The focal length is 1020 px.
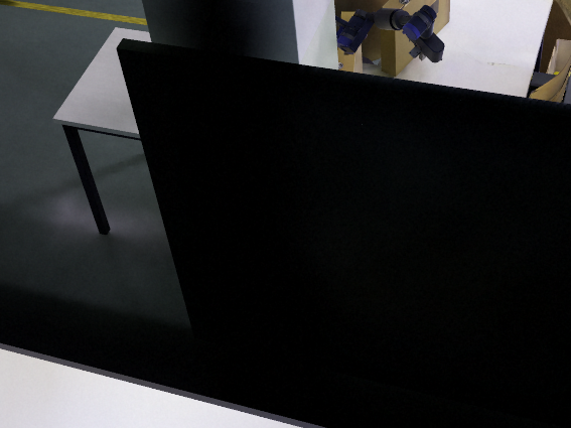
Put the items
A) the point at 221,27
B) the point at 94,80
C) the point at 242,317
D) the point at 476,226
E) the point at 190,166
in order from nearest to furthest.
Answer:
the point at 221,27 < the point at 476,226 < the point at 190,166 < the point at 242,317 < the point at 94,80

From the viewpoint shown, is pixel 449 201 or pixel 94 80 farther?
pixel 94 80

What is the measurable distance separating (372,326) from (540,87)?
109.9 centimetres

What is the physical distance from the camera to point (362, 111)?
9.753ft

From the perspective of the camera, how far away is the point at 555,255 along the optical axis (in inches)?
124.15

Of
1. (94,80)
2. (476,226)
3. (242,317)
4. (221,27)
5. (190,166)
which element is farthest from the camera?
(94,80)

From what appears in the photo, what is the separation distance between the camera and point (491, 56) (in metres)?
4.149

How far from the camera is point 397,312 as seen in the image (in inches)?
143.48

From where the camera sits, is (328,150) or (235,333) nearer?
(328,150)

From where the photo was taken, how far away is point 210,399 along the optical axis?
4.059 meters

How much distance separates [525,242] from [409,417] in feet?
3.475

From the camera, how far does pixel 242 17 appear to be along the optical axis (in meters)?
2.926

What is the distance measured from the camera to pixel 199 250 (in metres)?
3.765

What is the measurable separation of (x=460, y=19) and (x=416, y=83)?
155.6 cm

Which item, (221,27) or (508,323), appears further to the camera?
(508,323)

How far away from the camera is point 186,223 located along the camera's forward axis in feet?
12.028

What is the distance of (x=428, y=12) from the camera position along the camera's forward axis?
326.1 centimetres

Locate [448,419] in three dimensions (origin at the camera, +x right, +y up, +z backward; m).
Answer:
(0.619, -0.780, -3.893)

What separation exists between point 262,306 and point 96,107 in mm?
1080

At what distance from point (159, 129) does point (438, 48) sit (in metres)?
0.959

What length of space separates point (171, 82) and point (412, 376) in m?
1.530

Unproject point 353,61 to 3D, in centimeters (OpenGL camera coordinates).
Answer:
(24.9, 55.3, -373.0)

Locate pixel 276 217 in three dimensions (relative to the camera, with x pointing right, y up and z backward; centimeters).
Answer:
(-3.1, -1.0, -346.9)
